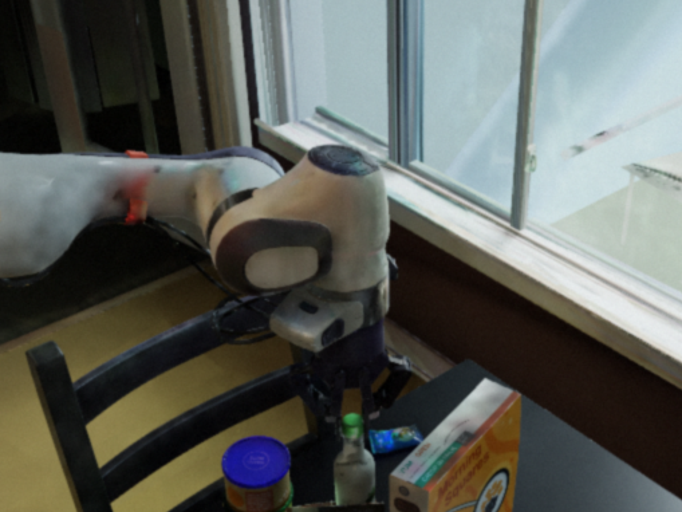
Compute the depth of the spot at pixel [381, 224] in camera coordinates. A rough figure will do. Say it as you would aloud.
Three feet
How far is the black chair at [190, 426] from me, looking through this camera? A rough figure will do. Say it as you would aloud.
Five feet
Verify: the spot at pixel [27, 164] has smaller depth from the camera than the spot at pixel [66, 390].
Yep
Distance of the small blue wrapper at [394, 441] relative to the nut can at [256, 468]? A rough figure will do. Say it as you would aloud.
One foot
Out of the small blue wrapper at [394, 441] and the spot at pixel [363, 369], which one is the farther away?
The small blue wrapper at [394, 441]
From the camera's viewpoint, is the nut can at [256, 468] closer in than the spot at pixel [528, 424]?
Yep
Camera-to-spot at pixel [129, 355] range? A rough figure will do. Say it as you would aloud.
Four feet
Say the depth of the spot at pixel [330, 429]. A rough figure will do. Say it as you would aloud.
Five feet
